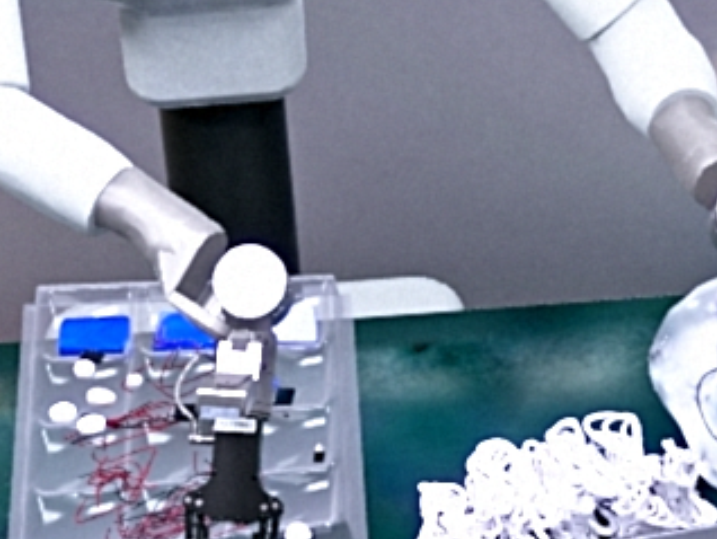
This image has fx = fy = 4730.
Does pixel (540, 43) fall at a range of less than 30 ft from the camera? Yes
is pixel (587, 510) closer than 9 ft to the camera No
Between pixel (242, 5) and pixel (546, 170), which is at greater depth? Pixel (546, 170)
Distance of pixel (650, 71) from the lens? Around 14.7 ft
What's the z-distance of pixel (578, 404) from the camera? Around 15.1 ft
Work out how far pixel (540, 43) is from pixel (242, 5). Around 4.9 ft
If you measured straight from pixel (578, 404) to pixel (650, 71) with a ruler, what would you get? Around 1.1 ft
